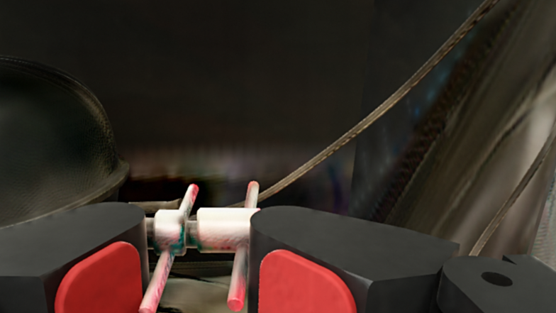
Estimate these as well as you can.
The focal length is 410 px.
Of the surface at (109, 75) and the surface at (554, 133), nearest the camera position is the surface at (554, 133).
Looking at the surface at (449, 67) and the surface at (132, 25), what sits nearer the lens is the surface at (449, 67).
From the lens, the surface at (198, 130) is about 352 millimetres away.
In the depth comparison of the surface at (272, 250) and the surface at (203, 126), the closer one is the surface at (272, 250).
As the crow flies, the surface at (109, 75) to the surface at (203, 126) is 87 millimetres.
